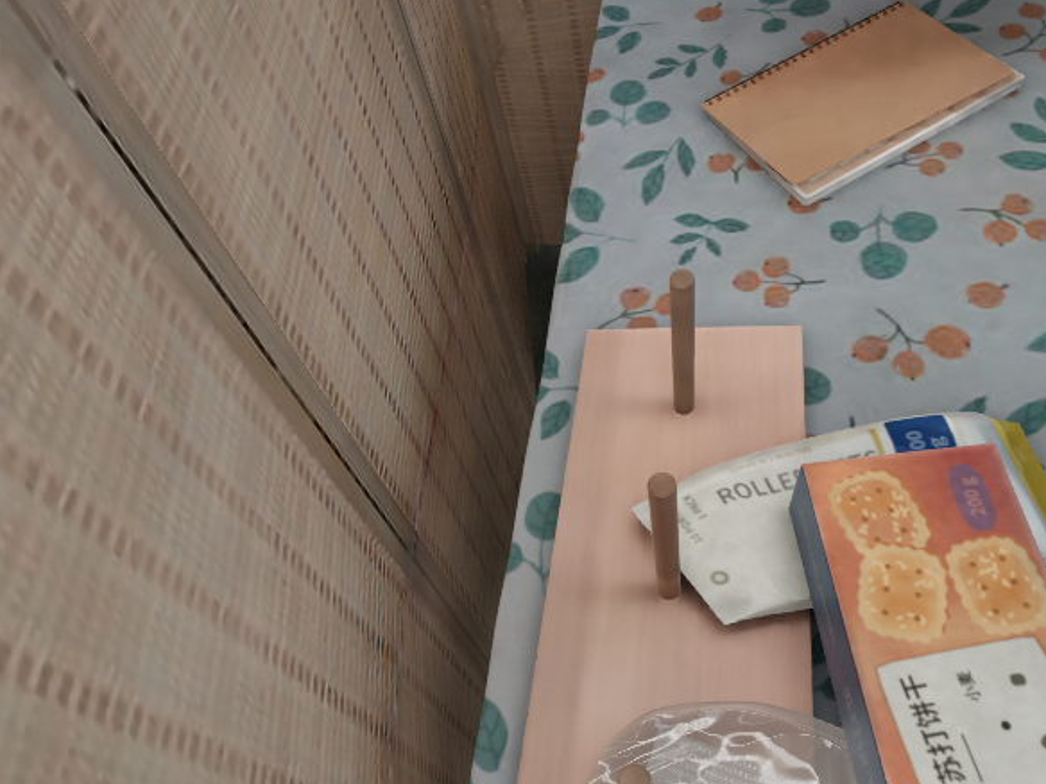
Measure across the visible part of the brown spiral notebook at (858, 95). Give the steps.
Physical size: about 21.0 cm
Edges: (748, 157), (963, 38)
Size in pixels = sqrt((963 - 748)^2 + (157 - 38)^2) = 246 px
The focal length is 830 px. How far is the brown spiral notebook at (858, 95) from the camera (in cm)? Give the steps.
Depth = focal length * physical size / size in pixels = 830 * 21.0 / 246 = 70.9 cm
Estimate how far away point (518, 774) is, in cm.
45.1
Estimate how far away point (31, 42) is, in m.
0.342
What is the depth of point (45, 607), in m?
0.293
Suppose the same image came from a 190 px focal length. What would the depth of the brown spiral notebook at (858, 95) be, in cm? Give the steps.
Depth = focal length * physical size / size in pixels = 190 * 21.0 / 246 = 16.2 cm
